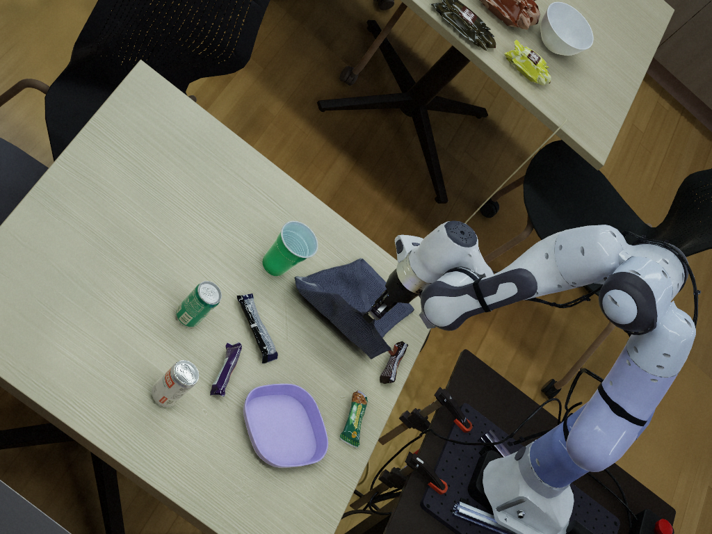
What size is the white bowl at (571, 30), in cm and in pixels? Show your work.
Real size ≈ 16.8 cm
Opposite edges: (542, 19), (592, 44)
Apparent size = √((592 - 542)² + (44 - 19)²) = 56 px
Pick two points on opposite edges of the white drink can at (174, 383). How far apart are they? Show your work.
Real size ≈ 5.7 cm
Opposite edges: (164, 373), (185, 394)
Apparent size = √((185 - 164)² + (394 - 373)²) = 30 px
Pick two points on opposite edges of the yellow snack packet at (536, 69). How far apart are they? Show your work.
Real size ≈ 14.3 cm
Opposite edges: (514, 50), (550, 82)
Apparent size = √((550 - 514)² + (82 - 50)²) = 48 px
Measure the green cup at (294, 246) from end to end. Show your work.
Real size ≈ 13.2 cm
Opposite edges: (276, 275), (307, 226)
Apparent size = √((307 - 276)² + (275 - 226)²) = 58 px
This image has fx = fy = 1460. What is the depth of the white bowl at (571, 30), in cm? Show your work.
Depth = focal length · real size / apparent size = 1460 · 16.8 / 56 = 438.0 cm
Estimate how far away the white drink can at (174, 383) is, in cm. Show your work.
Depth = focal length · real size / apparent size = 1460 · 5.7 / 30 = 277.4 cm
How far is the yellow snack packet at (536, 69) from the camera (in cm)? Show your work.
Depth = focal length · real size / apparent size = 1460 · 14.3 / 48 = 435.0 cm
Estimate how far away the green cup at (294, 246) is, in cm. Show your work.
Depth = focal length · real size / apparent size = 1460 · 13.2 / 58 = 332.3 cm
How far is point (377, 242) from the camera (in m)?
4.50
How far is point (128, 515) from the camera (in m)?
3.55
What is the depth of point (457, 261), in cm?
289.4
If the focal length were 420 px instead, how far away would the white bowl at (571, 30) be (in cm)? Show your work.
Depth = focal length · real size / apparent size = 420 · 16.8 / 56 = 126.0 cm
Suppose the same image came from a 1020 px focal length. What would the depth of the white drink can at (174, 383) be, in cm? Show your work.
Depth = focal length · real size / apparent size = 1020 · 5.7 / 30 = 193.8 cm
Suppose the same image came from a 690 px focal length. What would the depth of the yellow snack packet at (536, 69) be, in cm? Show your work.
Depth = focal length · real size / apparent size = 690 · 14.3 / 48 = 205.6 cm
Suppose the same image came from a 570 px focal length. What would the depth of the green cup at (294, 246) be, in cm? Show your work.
Depth = focal length · real size / apparent size = 570 · 13.2 / 58 = 129.7 cm
